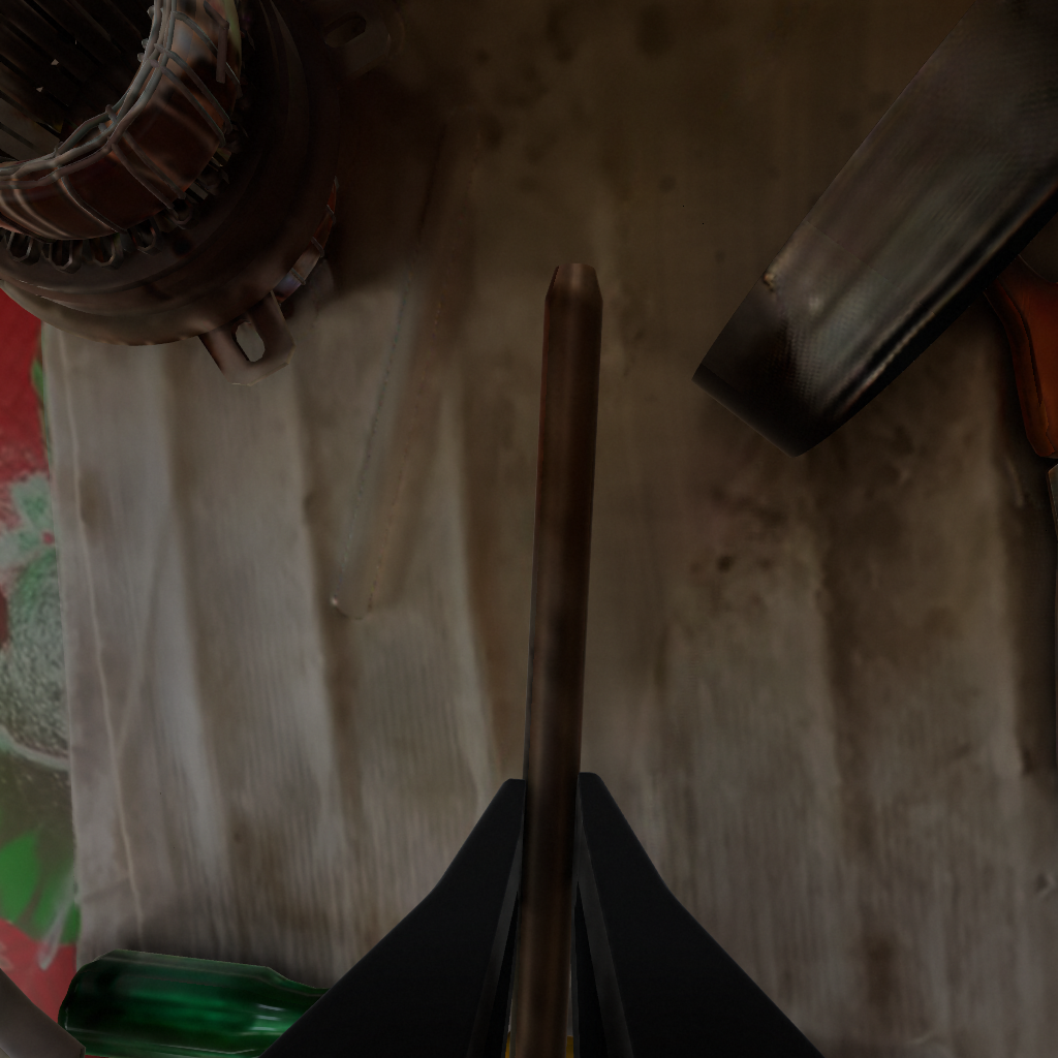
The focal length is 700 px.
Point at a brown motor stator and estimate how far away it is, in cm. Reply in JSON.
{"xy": [827, 358], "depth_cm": 12.5}
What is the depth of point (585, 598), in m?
0.105
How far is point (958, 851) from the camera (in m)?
0.197
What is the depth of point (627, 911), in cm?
6.7
